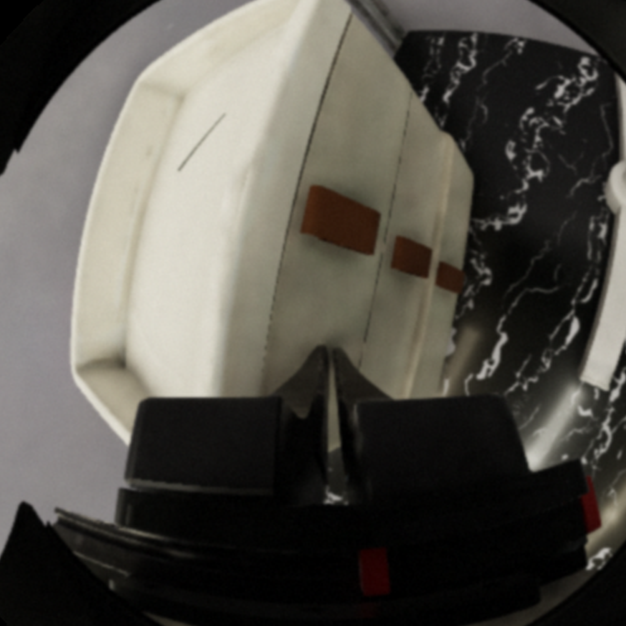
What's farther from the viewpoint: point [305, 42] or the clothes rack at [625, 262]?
clothes rack at [625, 262]
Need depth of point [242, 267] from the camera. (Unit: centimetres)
10.8
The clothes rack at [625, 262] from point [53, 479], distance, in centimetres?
73.5
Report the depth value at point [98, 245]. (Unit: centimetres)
20.7
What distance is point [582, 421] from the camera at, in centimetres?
19.6
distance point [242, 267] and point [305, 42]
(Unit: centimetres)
10.3
